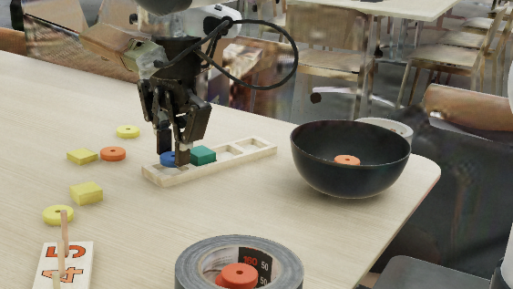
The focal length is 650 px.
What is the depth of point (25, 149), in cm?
96.7
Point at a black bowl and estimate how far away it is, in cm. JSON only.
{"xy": [331, 139], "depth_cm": 98.8}
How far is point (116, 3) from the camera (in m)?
1.518
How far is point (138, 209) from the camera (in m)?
0.829
